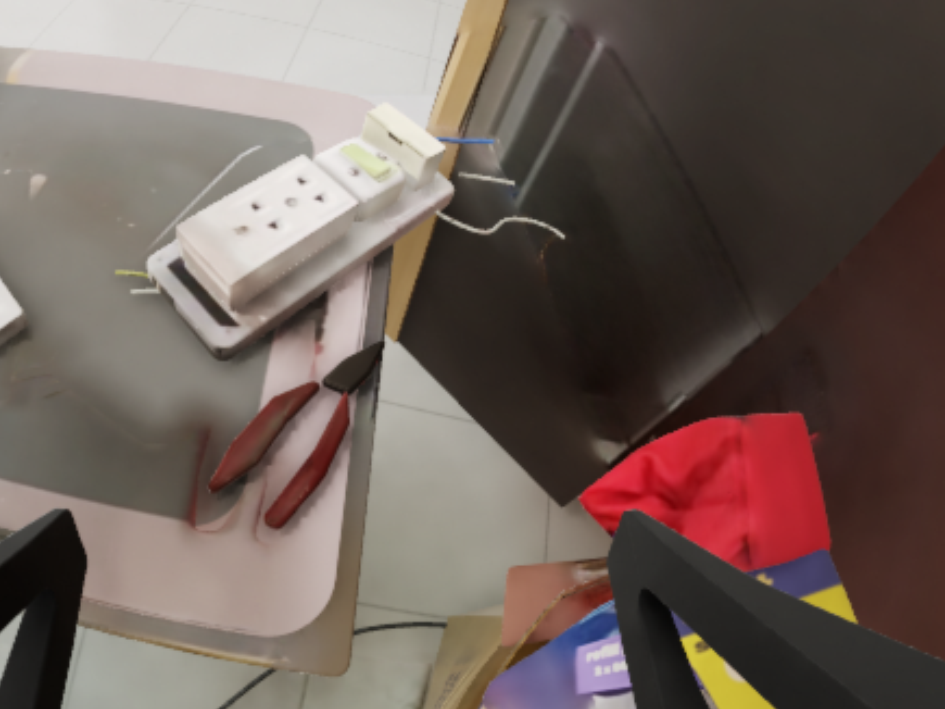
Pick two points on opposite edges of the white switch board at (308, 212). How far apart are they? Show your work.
Actual size ≈ 7.8 cm
Endpoints: (276, 167), (351, 273)
Size in pixels = sqrt((351 - 276)^2 + (273 - 167)^2) = 130 px
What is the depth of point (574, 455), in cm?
83.8
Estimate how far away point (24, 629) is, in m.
0.088
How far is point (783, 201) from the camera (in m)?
0.445
